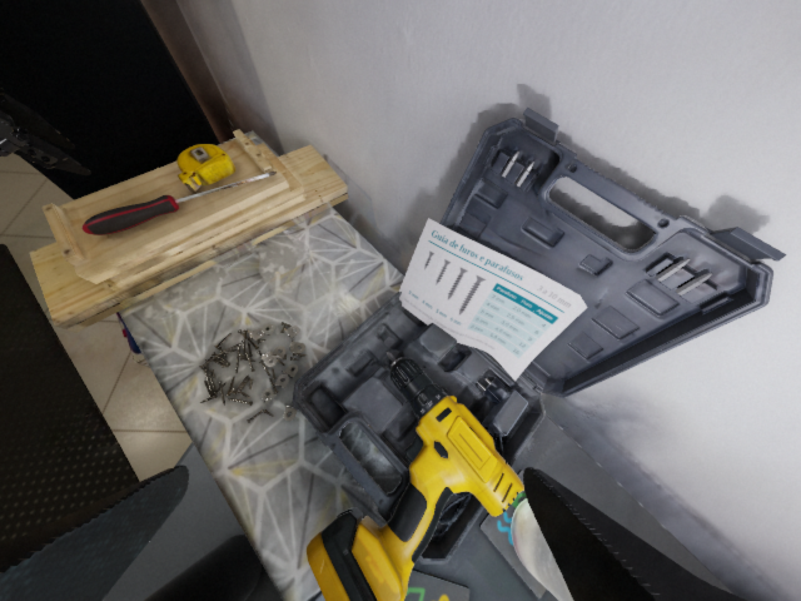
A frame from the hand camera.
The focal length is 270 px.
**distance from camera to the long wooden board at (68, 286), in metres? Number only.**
0.383

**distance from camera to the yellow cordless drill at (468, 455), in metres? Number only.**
0.278

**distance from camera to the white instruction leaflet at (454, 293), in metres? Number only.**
0.361

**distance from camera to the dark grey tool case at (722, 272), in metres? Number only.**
0.214

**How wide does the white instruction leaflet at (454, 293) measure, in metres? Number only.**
0.136

